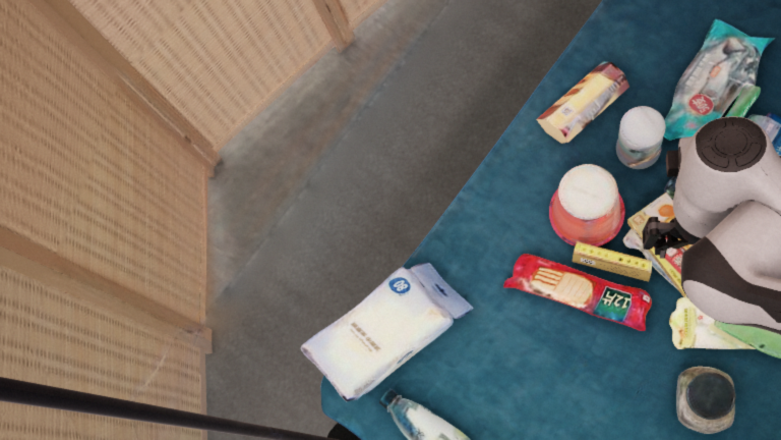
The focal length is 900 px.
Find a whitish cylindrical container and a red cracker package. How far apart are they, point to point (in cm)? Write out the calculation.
Whitish cylindrical container: pixel (644, 160), depth: about 144.8 cm
Red cracker package: pixel (563, 284), depth: about 141.4 cm
Difference in the image plane: about 23.9 cm
Depth difference = 144.8 - 141.4 = 3.4 cm
Straight-line distance = sqrt(difference in the image plane^2 + depth difference^2) = sqrt(23.9^2 + 3.4^2) = 24.1 cm
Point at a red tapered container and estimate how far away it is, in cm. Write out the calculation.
Pixel: (599, 215)
Edge pixels: (550, 205), (624, 205)
Apparent span = 624 - 550 = 74 px
Actual span: about 11.8 cm
Distance from the camera = focal length * actual span / apparent span = 900 * 11.8 / 74 = 143.5 cm
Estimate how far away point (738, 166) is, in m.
0.921
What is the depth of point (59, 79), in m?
1.704
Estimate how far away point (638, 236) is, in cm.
142.1
